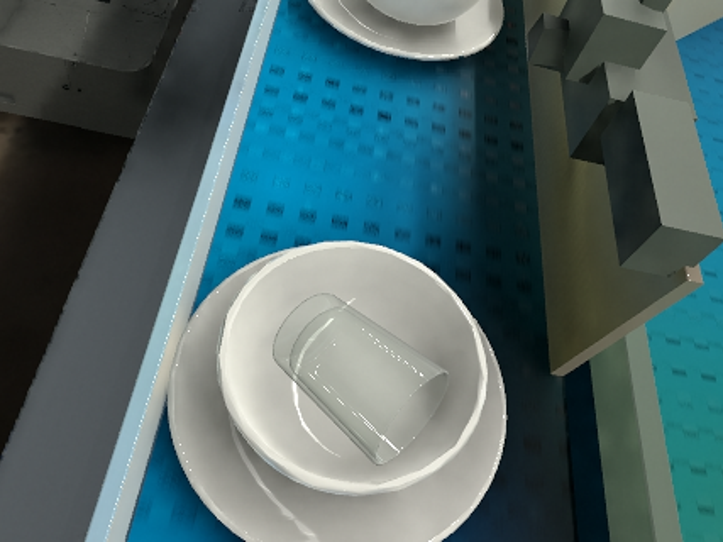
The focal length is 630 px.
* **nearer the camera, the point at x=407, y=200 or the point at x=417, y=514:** the point at x=417, y=514
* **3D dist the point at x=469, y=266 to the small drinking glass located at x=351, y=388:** 14.6 cm
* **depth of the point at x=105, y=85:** 127.6 cm
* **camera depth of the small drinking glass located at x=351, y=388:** 25.1 cm
